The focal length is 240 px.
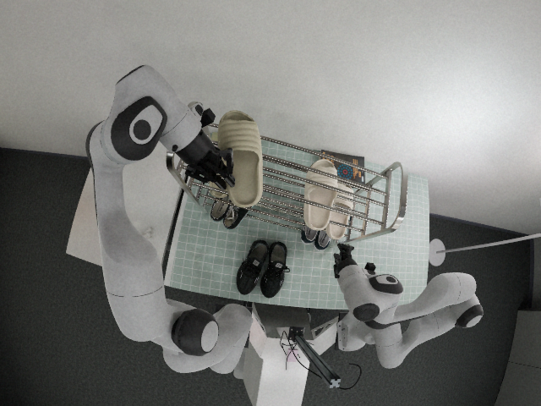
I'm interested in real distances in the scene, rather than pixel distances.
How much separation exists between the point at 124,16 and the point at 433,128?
1281 millimetres

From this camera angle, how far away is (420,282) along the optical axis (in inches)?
46.22

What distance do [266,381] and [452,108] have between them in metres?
1.557

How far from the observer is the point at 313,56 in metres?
0.673

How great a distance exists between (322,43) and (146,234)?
1.110 metres

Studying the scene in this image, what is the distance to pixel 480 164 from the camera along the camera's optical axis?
1024 mm

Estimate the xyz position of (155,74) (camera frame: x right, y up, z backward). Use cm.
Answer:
(-19.9, 22.4, -34.7)

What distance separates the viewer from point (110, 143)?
1.001ft

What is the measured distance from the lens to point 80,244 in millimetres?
1034

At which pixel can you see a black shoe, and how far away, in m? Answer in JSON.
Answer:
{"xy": [252, 270], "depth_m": 1.035}

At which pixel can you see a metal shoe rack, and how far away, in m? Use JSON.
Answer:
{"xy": [403, 204], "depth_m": 0.605}

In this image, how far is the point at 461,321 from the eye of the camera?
0.587m

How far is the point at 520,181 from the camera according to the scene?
1.031 meters

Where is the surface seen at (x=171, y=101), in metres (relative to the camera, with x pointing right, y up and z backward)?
(-0.176, 0.179, -0.378)

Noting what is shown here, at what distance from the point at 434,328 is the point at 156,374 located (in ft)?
6.605

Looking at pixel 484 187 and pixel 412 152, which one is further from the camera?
pixel 484 187

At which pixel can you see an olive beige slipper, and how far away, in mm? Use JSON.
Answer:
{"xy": [241, 137], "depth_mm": 554}

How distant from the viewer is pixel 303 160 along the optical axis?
1.269 meters

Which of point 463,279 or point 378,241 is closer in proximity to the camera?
point 463,279

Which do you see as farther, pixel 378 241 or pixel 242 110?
pixel 378 241
